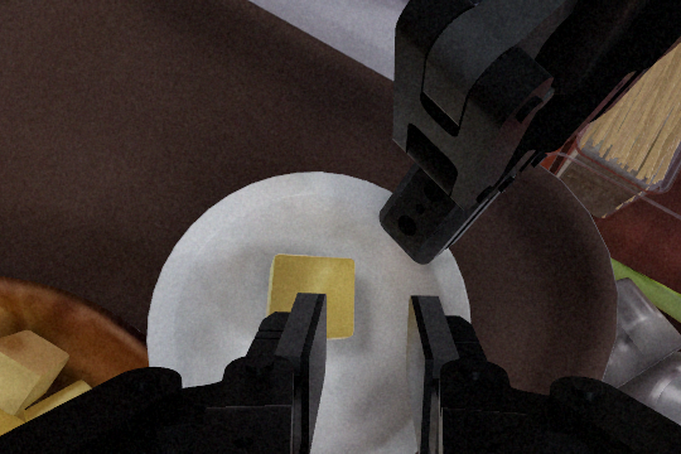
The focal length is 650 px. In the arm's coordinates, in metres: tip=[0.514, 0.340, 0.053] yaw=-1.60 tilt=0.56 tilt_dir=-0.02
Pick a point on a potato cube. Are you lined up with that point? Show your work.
Potato cube: pixel (24, 373)
Going straight down, the gripper lands at: (366, 368)
Error right in the image ≈ -0.109 m
Error up in the image ≈ -0.005 m
Image right, in the arm's axes = (cos(yaw), sin(yaw)) = (cos(-1.60), sin(-1.60)) = (-0.029, -1.000)
Image up, in the arm's axes = (-sin(yaw), cos(yaw)) = (1.000, -0.029)
Move = error right × image right + error up × image up = -0.109 × (-0.029, -1.000) + (-0.005) × (1.000, -0.029) = (-0.002, 0.109) m
New position = tip + move = (0.514, 0.340) + (-0.002, 0.109) = (0.512, 0.449) m
Length of the move = √((-0.002)² + 0.109²) = 0.109 m
Lined up (within 0.02 m)? 0.109 ≥ 0.02, so no
